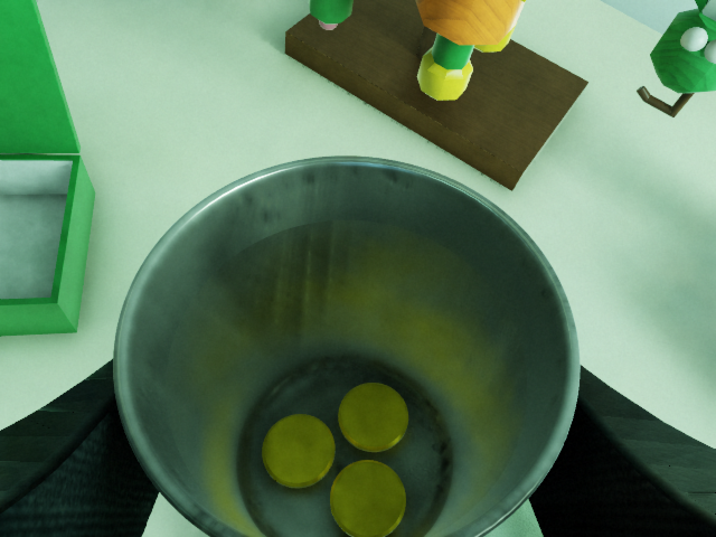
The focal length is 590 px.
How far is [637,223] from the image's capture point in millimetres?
349

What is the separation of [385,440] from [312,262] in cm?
5.6

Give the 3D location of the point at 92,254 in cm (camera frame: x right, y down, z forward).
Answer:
(-13.1, -0.7, 29.0)

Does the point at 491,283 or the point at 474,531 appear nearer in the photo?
the point at 474,531

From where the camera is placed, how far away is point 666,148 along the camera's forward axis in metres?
0.385

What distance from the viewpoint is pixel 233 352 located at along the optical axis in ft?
0.467

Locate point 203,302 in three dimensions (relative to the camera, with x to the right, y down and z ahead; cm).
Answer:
(-3.2, 0.7, 12.3)

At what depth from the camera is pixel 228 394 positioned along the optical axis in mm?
147

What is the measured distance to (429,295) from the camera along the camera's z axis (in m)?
0.142

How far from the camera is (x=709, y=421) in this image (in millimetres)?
290

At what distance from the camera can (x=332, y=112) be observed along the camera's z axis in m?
0.360

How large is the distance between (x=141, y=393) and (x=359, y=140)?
27.6 centimetres

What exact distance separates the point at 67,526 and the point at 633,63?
46.0cm

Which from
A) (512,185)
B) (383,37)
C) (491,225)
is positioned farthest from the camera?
(383,37)

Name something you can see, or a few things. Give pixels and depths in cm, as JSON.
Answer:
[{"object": "coin", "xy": [359, 493], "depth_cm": 15.4}, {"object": "green toy", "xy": [694, 67], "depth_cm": 27.1}]

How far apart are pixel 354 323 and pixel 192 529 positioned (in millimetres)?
132

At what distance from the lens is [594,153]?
37.3cm
